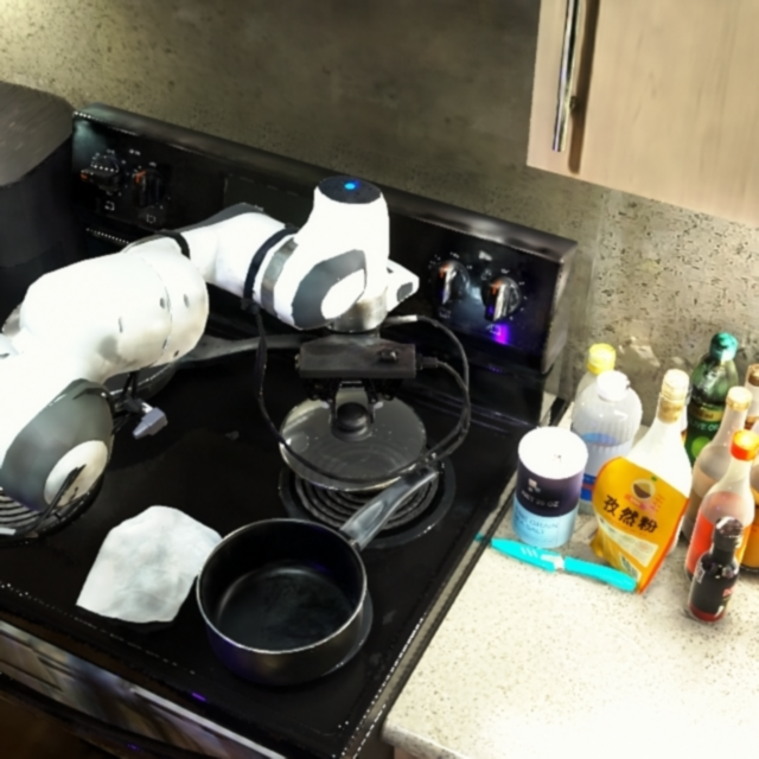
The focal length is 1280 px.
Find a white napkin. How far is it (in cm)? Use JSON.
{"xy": [154, 568], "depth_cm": 158.8}
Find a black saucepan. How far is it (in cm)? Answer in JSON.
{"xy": [308, 600], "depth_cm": 153.7}
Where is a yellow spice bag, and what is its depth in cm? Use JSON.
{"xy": [643, 520], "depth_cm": 158.3}
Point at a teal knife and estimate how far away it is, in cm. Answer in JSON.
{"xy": [531, 554], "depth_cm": 165.6}
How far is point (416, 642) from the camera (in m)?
1.520
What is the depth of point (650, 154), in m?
1.213
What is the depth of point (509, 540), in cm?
168.6
